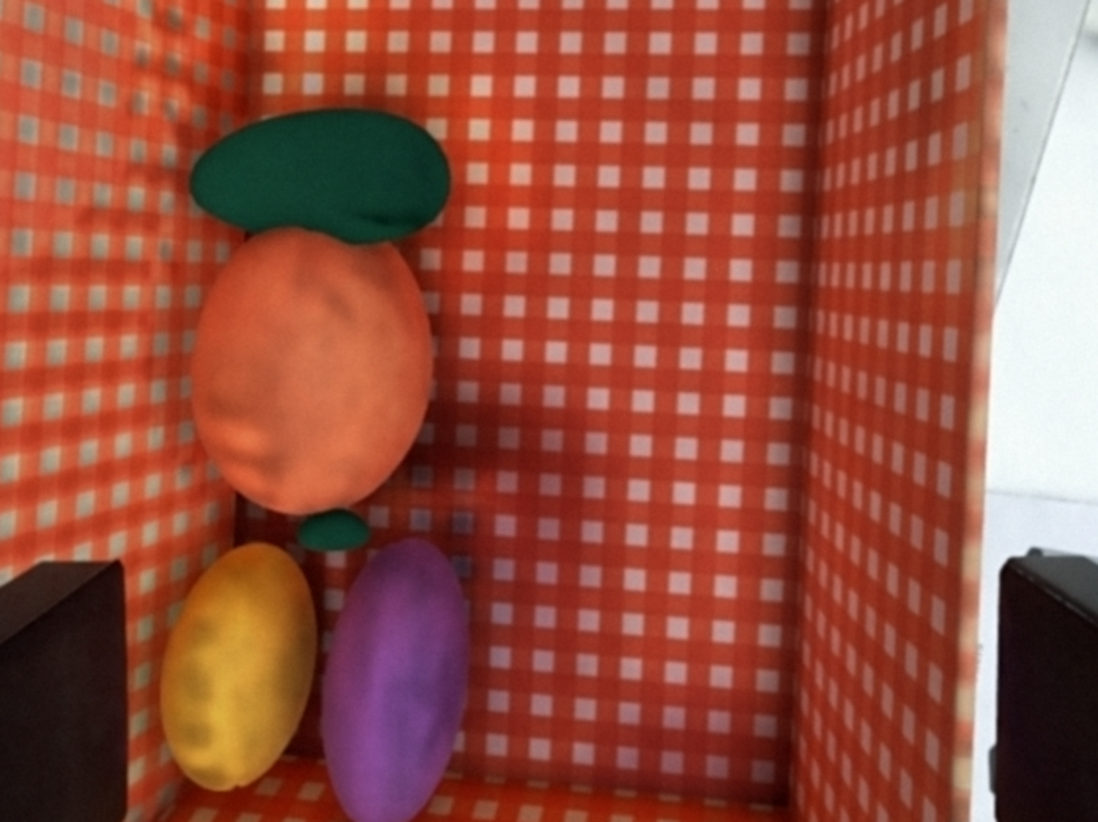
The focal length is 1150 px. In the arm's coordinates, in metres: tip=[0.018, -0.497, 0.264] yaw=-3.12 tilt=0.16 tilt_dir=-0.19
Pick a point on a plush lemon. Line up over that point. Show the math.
Plush lemon: at (224, 622)
Where the gripper would land: (672, 416)
Offset right in the picture ≈ -0.094 m
Offset up in the picture ≈ -0.041 m
Picture right, in the arm's axes = (cos(yaw), sin(yaw)) = (cos(-3.12), sin(-3.12)) = (-1.000, -0.022)
Picture up, in the arm's axes = (-sin(yaw), cos(yaw)) = (0.022, -1.000)
Move = offset right × picture right + offset up × picture up = -0.094 × (-1.000, -0.022) + (-0.041) × (0.022, -1.000) = (0.093, 0.043) m
New position = tip + move = (0.018, -0.497) + (0.093, 0.043) = (0.111, -0.454) m
Distance to move = √(0.093² + 0.043²) = 0.102 m
Lined up already (within 0.02 m)? 0.102 ≥ 0.02, so no
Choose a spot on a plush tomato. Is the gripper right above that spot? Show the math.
Plush tomato: at (282, 403)
Where the gripper would land: (672, 416)
Offset right in the picture ≈ -0.078 m
Offset up in the picture ≈ 0.008 m
Picture right, in the arm's axes = (cos(yaw), sin(yaw)) = (cos(-3.12), sin(-3.12)) = (-1.000, -0.022)
Picture up, in the arm's axes = (-sin(yaw), cos(yaw)) = (0.022, -1.000)
Move = offset right × picture right + offset up × picture up = -0.078 × (-1.000, -0.022) + 0.008 × (0.022, -1.000) = (0.078, -0.006) m
New position = tip + move = (0.018, -0.497) + (0.078, -0.006) = (0.096, -0.503) m
Distance to move = √(0.078² + (-0.006)²) = 0.078 m
Lined up (within 0.02 m)? 0.078 ≥ 0.02, so no
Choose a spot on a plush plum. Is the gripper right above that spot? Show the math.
Plush plum: at (410, 681)
Where the gripper would land: (672, 416)
Offset right in the picture ≈ -0.051 m
Offset up in the picture ≈ -0.050 m
Picture right, in the arm's axes = (cos(yaw), sin(yaw)) = (cos(-3.12), sin(-3.12)) = (-1.000, -0.022)
Picture up, in the arm's axes = (-sin(yaw), cos(yaw)) = (0.022, -1.000)
Move = offset right × picture right + offset up × picture up = -0.051 × (-1.000, -0.022) + (-0.050) × (0.022, -1.000) = (0.050, 0.051) m
New position = tip + move = (0.018, -0.497) + (0.050, 0.051) = (0.068, -0.446) m
Distance to move = √(0.050² + 0.051²) = 0.071 m
Lined up (within 0.02 m)? 0.071 ≥ 0.02, so no
